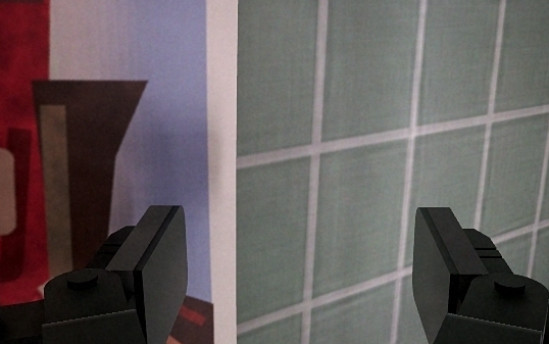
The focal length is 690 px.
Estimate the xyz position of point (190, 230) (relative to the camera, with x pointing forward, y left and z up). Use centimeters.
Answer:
(17.3, 2.1, -1.5)

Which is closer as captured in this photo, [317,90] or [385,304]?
[317,90]

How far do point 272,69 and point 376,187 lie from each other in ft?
0.183

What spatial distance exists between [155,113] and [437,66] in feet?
0.325

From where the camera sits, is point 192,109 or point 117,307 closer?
point 117,307

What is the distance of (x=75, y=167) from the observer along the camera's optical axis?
0.496ft

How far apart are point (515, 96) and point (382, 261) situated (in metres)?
0.079

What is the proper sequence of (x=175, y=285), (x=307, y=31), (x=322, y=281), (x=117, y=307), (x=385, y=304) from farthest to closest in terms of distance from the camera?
(x=385, y=304)
(x=322, y=281)
(x=307, y=31)
(x=175, y=285)
(x=117, y=307)

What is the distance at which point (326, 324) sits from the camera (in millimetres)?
214

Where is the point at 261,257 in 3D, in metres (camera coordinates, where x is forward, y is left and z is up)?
(0.191, 0.004, -0.024)

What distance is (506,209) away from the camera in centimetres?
25.9

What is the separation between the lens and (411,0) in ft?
0.666

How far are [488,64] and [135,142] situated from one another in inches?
5.13

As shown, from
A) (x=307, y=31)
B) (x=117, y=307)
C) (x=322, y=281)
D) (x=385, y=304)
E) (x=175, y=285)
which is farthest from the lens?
(x=385, y=304)

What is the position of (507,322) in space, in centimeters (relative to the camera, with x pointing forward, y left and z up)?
(9.9, -3.4, -2.2)

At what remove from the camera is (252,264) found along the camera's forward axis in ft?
0.624

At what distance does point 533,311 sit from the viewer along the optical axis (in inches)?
4.00

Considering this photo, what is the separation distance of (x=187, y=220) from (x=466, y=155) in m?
0.110

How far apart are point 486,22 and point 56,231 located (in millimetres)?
152

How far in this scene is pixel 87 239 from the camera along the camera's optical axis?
0.157m

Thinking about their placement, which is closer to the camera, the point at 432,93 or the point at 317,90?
the point at 317,90

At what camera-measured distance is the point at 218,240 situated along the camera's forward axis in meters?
0.180

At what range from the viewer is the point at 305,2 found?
180 millimetres
